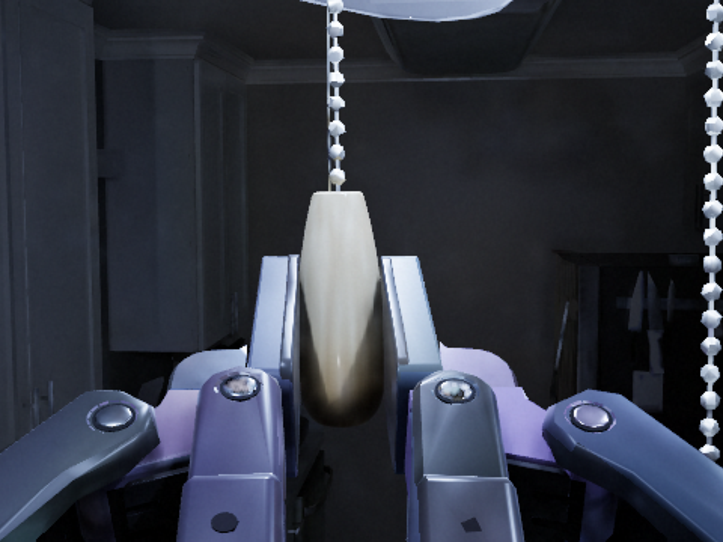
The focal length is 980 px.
- Point [0, 167] or point [631, 520], which one's closer?
- Point [631, 520]
- Point [427, 482] or point [32, 208], which one's closer?
- Point [427, 482]
- Point [9, 32] or point [42, 500], which one's closer?
- Point [42, 500]
- How far is point [631, 520] away from point [427, 482] in m?
- Roughly 0.04 m
